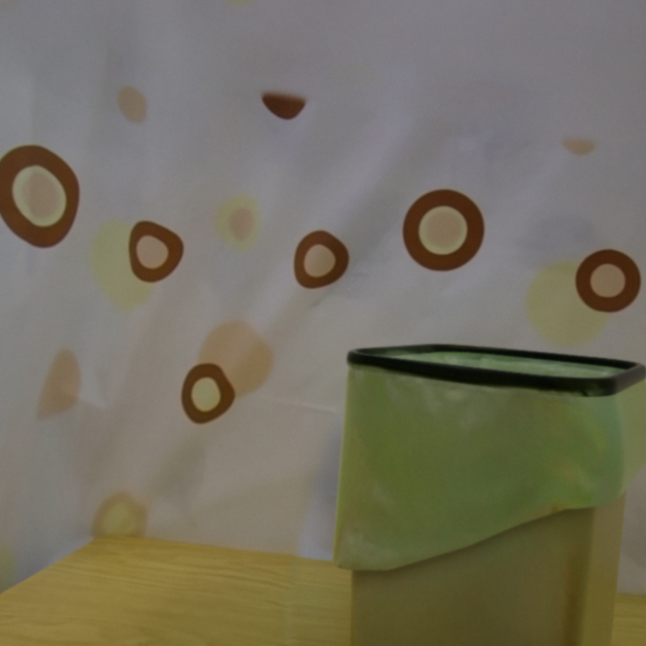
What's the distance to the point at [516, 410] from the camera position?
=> 0.387 m
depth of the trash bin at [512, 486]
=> 0.391 m
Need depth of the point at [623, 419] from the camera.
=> 0.396 m
